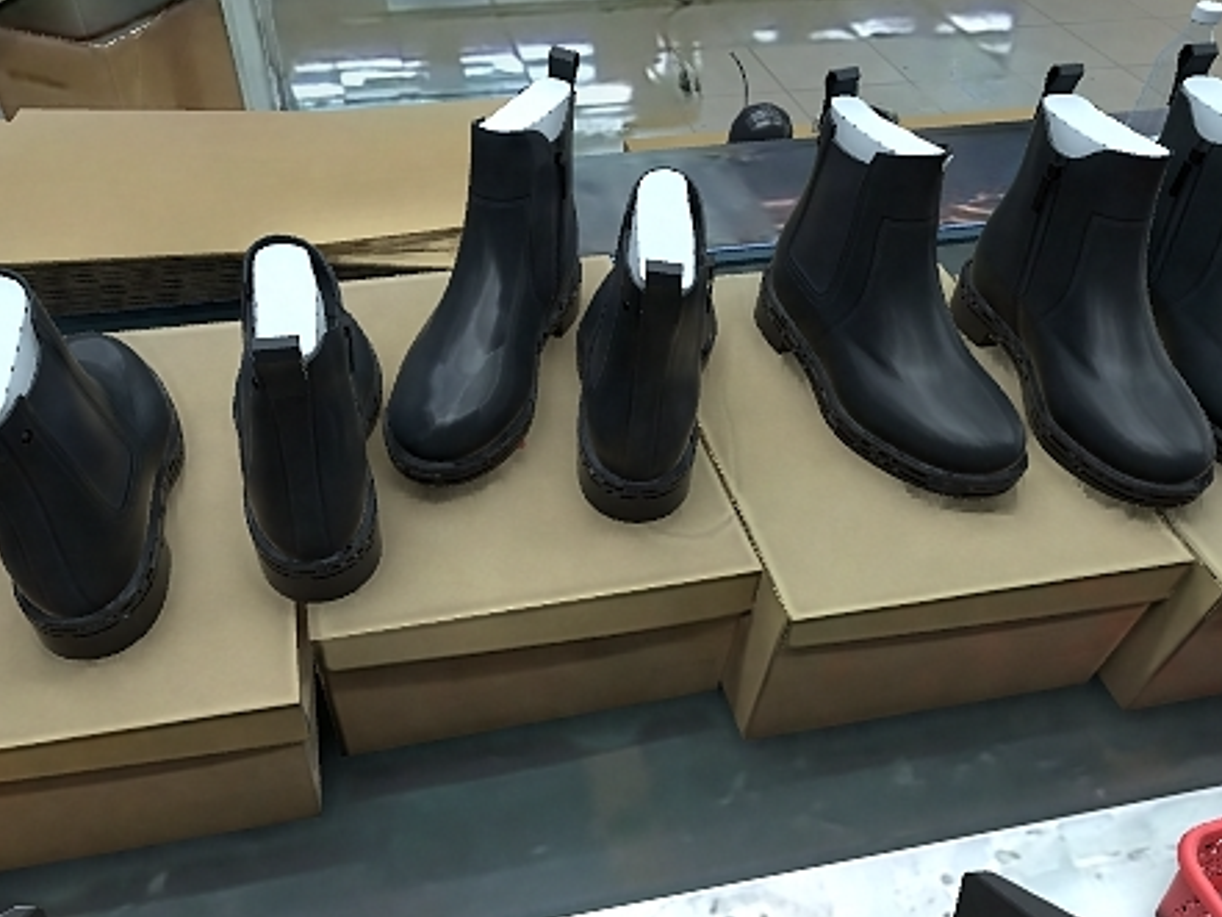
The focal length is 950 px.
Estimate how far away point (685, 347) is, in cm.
49.9
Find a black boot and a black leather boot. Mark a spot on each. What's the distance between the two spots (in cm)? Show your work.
Black boot: at (863, 311), depth ~ 59.7 cm
Black leather boot: at (530, 283), depth ~ 60.2 cm
Gap across the image ~ 20.9 cm
Depth gap = 60.2 - 59.7 = 0.5 cm
Total distance = sqrt(gap across the image**2 + depth gap**2) = sqrt(20.9**2 + 0.5**2) = 20.9 cm
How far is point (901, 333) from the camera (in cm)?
58.5
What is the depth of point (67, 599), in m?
0.465
